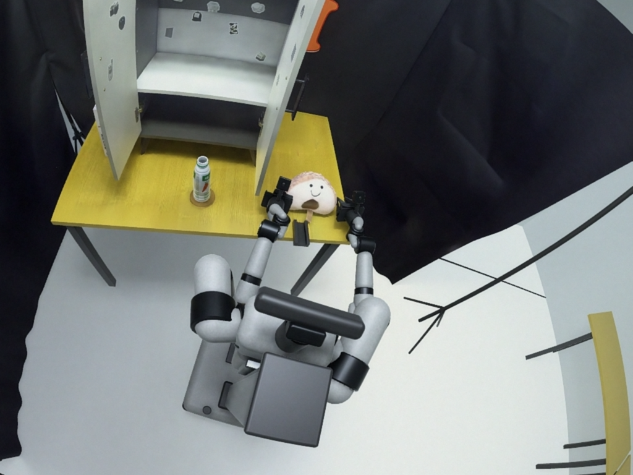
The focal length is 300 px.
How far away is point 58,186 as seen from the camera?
1285 millimetres

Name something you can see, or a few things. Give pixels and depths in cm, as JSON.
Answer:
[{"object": "plush toy", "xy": [308, 193], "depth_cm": 108.6}, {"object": "white plastic bottle", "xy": [204, 196], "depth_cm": 101.6}]

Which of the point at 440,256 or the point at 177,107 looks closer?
the point at 177,107

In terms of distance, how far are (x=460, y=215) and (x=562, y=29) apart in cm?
105.3

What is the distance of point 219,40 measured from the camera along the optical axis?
0.951 m

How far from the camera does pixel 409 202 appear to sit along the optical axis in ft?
5.441

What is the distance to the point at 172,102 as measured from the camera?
1.082m

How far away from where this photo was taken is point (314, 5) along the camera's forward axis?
47.0 centimetres

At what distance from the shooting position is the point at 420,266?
5.830ft

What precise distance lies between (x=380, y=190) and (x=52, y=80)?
197.0 cm

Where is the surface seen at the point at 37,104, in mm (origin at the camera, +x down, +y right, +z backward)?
(-651, -1370, -914)

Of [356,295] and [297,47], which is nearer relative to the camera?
[297,47]

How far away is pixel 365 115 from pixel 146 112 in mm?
1099

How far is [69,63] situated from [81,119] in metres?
0.355

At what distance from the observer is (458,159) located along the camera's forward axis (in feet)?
4.462

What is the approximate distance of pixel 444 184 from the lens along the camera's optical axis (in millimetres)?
1462

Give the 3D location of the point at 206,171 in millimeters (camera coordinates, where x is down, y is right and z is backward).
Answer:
(-216, -362, -925)

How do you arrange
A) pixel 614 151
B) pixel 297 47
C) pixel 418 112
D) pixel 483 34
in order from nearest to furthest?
pixel 297 47, pixel 614 151, pixel 483 34, pixel 418 112
